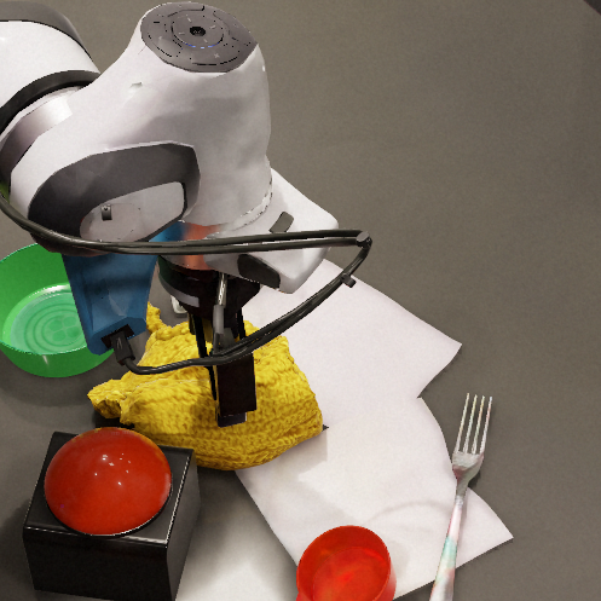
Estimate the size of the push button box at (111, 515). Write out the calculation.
Actual size ≈ 13.1 cm
Endpoints: (99, 598), (124, 428)
Size in pixels = sqrt((124 - 99)^2 + (598 - 428)^2) = 172 px
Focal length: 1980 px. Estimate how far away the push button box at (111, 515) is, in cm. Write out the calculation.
Depth = focal length * actual size / size in pixels = 1980 * 13.1 / 172 = 150.8 cm
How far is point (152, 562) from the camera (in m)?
1.406
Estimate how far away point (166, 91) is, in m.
1.203
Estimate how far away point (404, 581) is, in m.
1.481
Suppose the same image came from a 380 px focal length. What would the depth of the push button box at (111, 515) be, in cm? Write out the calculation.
Depth = focal length * actual size / size in pixels = 380 * 13.1 / 172 = 28.9 cm
